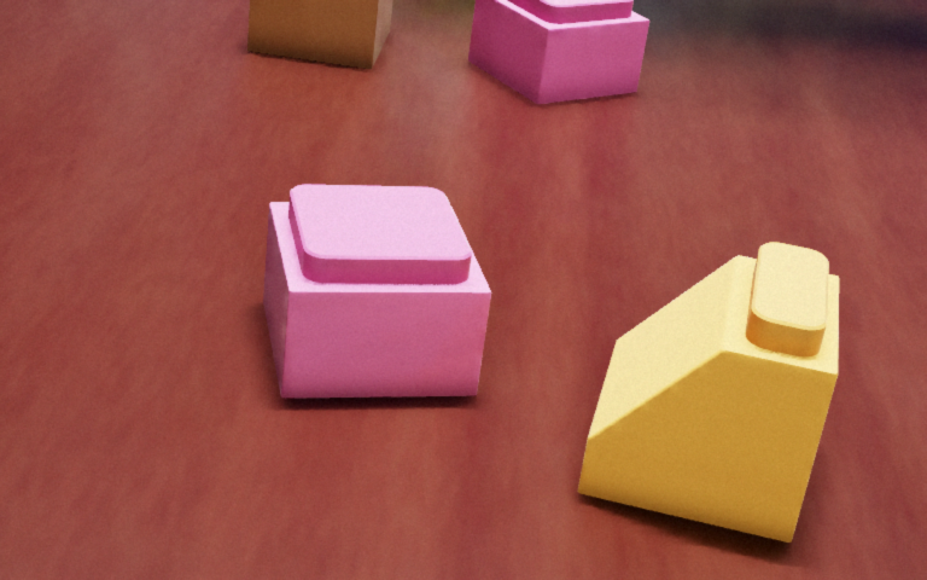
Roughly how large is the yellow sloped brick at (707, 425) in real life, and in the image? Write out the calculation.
True size ≈ 4.1 cm
Edge pixels: (686, 518), (747, 257)
Size in pixels = √((747 − 686)² + (518 − 257)²) = 268 px
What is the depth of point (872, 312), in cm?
28.2
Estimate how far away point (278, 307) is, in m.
0.24
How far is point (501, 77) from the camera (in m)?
0.37
